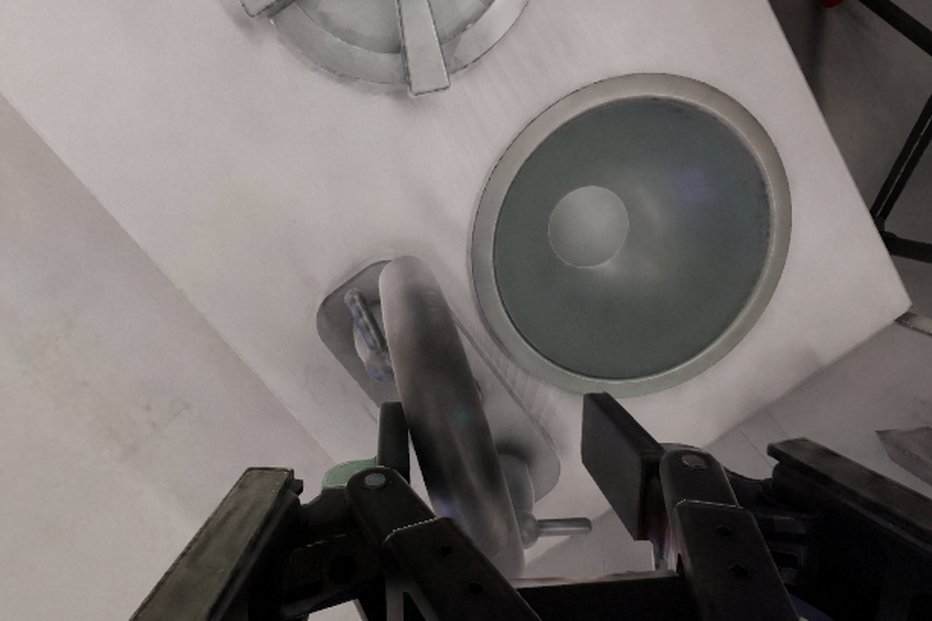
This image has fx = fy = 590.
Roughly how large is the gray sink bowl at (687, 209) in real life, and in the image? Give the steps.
Actual size ≈ 16.4 cm
Edge pixels: (511, 356), (752, 114)
Size in the image = √((752 - 511)² + (356 - 114)²) = 342 px
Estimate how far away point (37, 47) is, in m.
0.249
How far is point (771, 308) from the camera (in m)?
0.314
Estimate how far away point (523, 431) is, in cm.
30.1
